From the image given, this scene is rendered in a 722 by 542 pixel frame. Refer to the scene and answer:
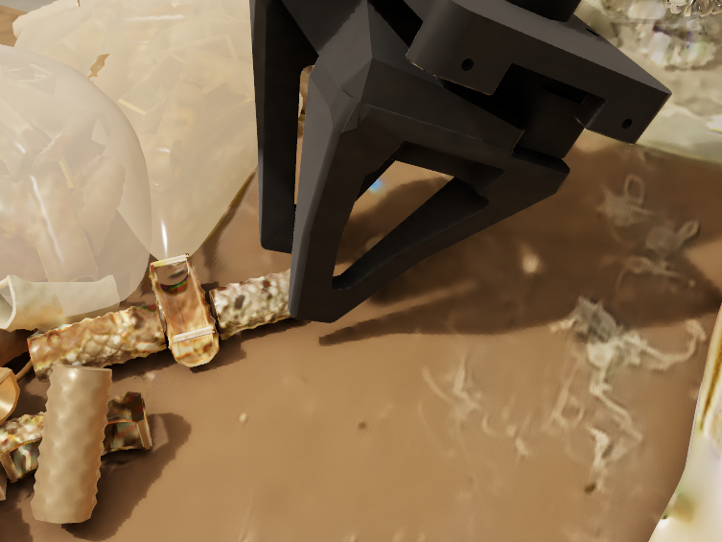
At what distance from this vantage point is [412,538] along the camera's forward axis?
0.193m

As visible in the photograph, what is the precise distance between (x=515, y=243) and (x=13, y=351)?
15.8cm

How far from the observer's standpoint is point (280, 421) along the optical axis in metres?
0.219

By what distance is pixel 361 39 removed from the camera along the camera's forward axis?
0.545 ft

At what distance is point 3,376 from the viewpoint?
0.192 metres

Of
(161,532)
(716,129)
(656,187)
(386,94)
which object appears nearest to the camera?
(386,94)

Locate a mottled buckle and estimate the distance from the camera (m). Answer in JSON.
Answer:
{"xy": [228, 299], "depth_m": 0.232}

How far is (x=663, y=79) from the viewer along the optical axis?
0.359m

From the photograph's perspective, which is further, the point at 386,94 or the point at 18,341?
the point at 18,341

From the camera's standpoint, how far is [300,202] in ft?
0.652

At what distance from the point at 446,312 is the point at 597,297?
1.89 inches

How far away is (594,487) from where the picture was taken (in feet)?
0.666

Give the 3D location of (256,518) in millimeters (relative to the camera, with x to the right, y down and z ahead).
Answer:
(-25, 60, 197)

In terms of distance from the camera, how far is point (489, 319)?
246 millimetres

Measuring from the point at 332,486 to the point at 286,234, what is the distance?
0.263 ft

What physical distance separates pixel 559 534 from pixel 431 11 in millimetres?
124

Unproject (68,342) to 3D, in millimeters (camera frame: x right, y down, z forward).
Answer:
(-78, 19, 217)

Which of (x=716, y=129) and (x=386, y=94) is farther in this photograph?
(x=716, y=129)
